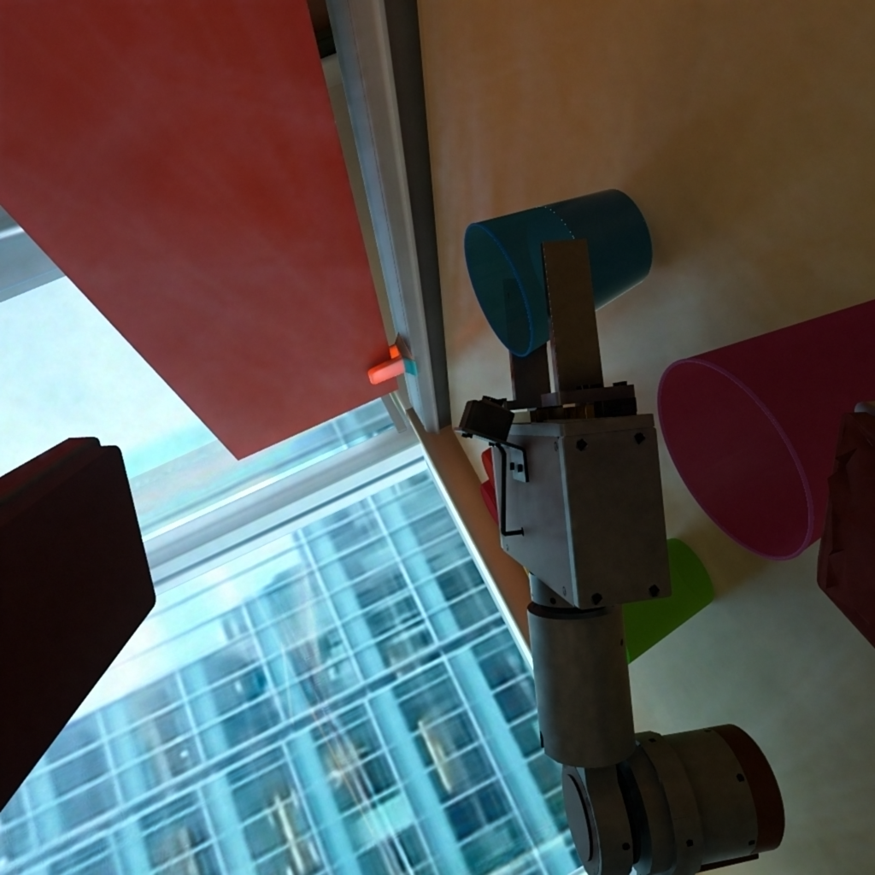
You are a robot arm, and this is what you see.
pixel 762,61 camera range	24.6 cm
end-effector offset to pixel 775,590	19.2 cm right, 19.2 cm down, 28.7 cm forward
distance camera to pixel 759,61	24.7 cm
Aim at pixel 759,61 image vertical direction	Up
pixel 759,61 lateral side vs the fingertips	Right
gripper-frame in-plane gripper move to pixel 762,61	10.8 cm right, 8.0 cm up
